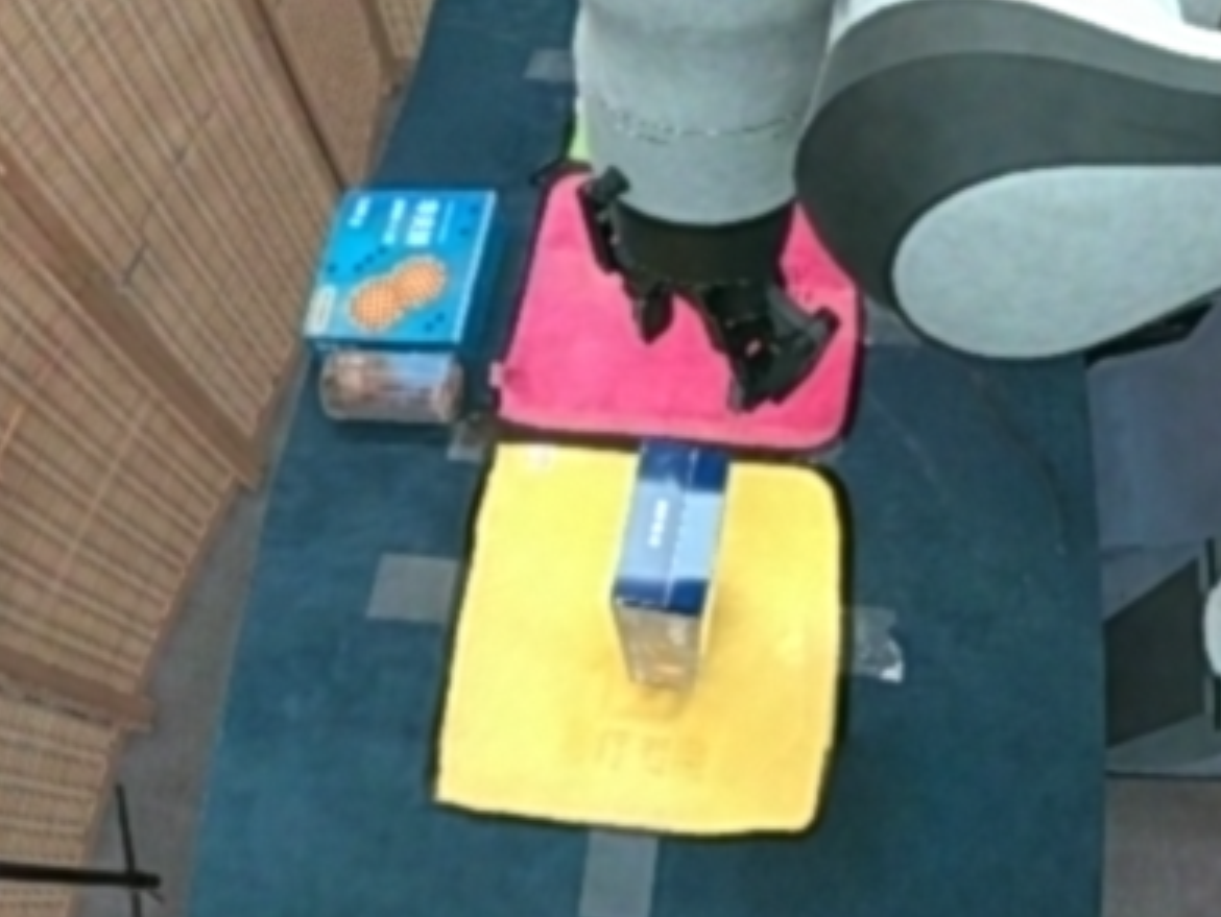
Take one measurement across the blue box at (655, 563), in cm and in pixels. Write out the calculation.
Real size ≈ 5.5 cm
Endpoints: (617, 557), (716, 573)
Apparent size = √((716 − 617)² + (573 − 557)²) = 100 px
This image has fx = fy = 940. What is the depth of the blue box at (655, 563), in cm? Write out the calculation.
Depth = focal length × real size / apparent size = 940 × 5.5 / 100 = 51.7 cm
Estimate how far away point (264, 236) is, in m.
1.345
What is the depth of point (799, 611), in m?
0.724
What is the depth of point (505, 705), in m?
0.692
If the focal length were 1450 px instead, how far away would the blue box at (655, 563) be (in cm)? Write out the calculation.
Depth = focal length × real size / apparent size = 1450 × 5.5 / 100 = 79.8 cm
